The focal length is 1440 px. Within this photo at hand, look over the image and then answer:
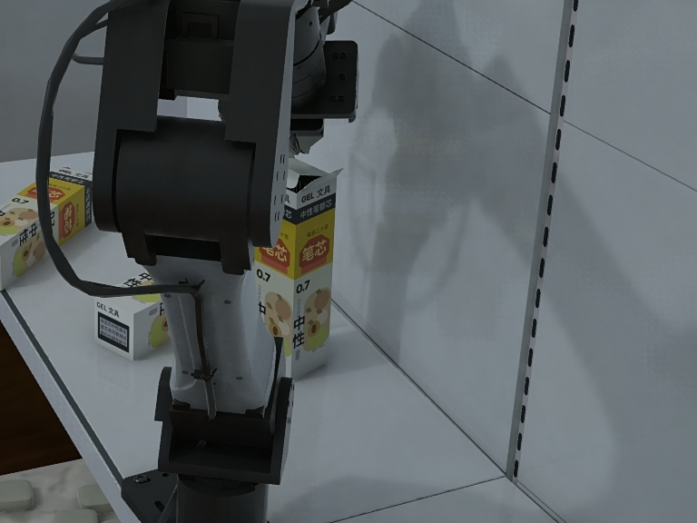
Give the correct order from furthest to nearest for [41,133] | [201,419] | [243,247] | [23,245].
[23,245] > [201,419] > [243,247] > [41,133]

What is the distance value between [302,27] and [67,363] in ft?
1.298

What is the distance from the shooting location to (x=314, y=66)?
1.028 m

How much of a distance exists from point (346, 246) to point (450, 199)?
0.657 feet

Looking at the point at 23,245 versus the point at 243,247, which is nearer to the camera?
the point at 243,247

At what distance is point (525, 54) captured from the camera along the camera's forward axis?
101.0 centimetres

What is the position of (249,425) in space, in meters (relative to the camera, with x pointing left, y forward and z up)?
(0.064, 0.927, -0.106)

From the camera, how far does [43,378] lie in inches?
47.80

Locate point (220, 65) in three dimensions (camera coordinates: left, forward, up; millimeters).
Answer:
(66, 733, 100)

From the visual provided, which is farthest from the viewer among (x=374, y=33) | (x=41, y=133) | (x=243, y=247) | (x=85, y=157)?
(x=85, y=157)

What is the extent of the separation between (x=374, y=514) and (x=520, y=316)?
182 mm

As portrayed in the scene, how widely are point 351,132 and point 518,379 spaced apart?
299 millimetres

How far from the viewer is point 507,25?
102.5 centimetres

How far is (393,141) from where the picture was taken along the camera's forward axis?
47.32 inches

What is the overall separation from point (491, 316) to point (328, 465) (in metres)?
0.171

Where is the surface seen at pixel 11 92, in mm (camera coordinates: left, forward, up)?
(500, 2128, 251)

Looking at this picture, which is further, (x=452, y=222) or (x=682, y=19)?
(x=452, y=222)

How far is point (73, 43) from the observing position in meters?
0.674

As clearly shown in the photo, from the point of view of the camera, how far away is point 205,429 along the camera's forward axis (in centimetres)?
94.1

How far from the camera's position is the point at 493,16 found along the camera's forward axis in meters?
1.040

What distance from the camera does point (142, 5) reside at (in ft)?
2.330

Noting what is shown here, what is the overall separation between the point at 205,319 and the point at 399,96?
421mm

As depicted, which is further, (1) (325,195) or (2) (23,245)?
(2) (23,245)
